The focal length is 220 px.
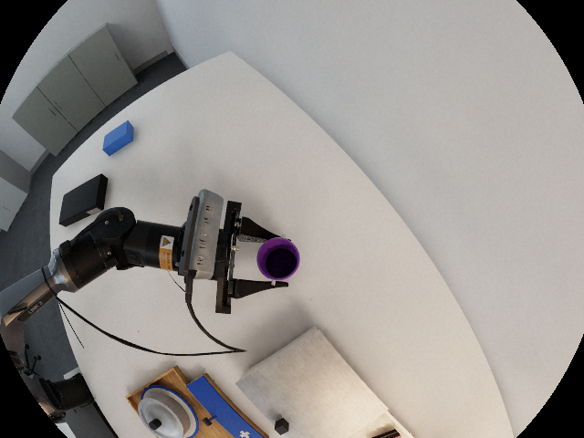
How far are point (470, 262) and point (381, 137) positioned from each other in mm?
237

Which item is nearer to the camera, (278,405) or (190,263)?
(190,263)

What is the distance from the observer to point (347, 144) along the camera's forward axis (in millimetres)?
389

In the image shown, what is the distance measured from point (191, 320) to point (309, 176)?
0.33 m

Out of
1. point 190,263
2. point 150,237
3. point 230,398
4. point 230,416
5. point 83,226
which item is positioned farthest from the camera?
point 83,226

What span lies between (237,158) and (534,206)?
46.8 centimetres

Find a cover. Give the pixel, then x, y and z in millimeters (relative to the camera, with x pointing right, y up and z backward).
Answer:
(161,414), at (-212, -317, -199)

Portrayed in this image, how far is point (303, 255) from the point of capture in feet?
1.12

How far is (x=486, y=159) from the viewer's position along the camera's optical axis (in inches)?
6.18

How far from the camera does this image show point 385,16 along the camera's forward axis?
0.491 feet

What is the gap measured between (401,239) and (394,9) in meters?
0.35

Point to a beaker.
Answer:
(276, 255)

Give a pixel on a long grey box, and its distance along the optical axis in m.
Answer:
(298, 372), 0.238 m

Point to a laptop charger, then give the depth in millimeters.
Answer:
(74, 204), 348 millimeters

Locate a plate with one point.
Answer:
(188, 434)

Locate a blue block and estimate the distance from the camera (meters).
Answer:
(124, 131), 0.408 meters

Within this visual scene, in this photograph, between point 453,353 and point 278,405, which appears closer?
point 278,405

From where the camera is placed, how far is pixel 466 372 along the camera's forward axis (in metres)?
0.25

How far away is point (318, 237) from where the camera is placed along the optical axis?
0.35 meters

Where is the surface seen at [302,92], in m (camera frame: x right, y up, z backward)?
(0.022, 0.269, -0.406)

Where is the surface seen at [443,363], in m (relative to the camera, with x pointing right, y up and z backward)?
(0.281, -0.268, -0.266)

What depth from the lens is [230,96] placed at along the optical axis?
1.557 ft

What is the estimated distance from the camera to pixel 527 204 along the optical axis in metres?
0.13
